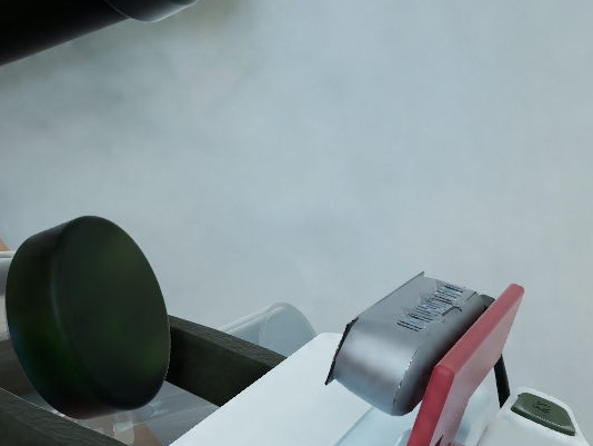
Where along the depth axis is the spot at pixel (x=294, y=397), counting from the camera in m?
Roughly 0.408 m from the viewpoint.
Please report the distance between the lens and the spot at pixel (x=107, y=368). [m]
Estimated at 0.385 m.
Checking: how far is the spot at pixel (x=510, y=426) from my camera right now in m?
Maybe 0.370 m.
From the camera, how far is the spot at pixel (x=140, y=390) in m?
Around 0.399 m.
Compute the depth difference, the spot at pixel (x=152, y=349) minus the spot at pixel (x=408, y=334). [m]
Estimated 0.082 m.
Distance of the spot at pixel (x=128, y=352) from the lens in m?
0.400 m or so.
